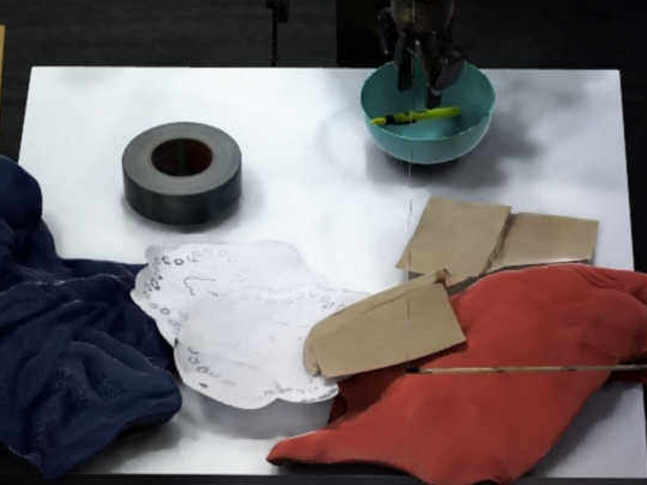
1. Can you tell how far the brown paper at (345, 340) is from the camera?
3.74 m
2. Could you check if the paper doily at (237, 369) is closer to the camera than 8 m? Yes or no?
yes
3. How far into the scene is point (542, 354), counting from the camera?
3.70 m
4. Can you tell how far point (534, 111) is from the camera?
4.16 m
5. Next, the distance between the grey tape roll at (214, 156) and the paper doily at (237, 369).
0.37 m
6. How far does point (22, 170) lie from the point of view of this shot?
3.96 m
7. What's the spatial distance between the brown paper at (345, 340) and point (514, 336)?
0.19 m
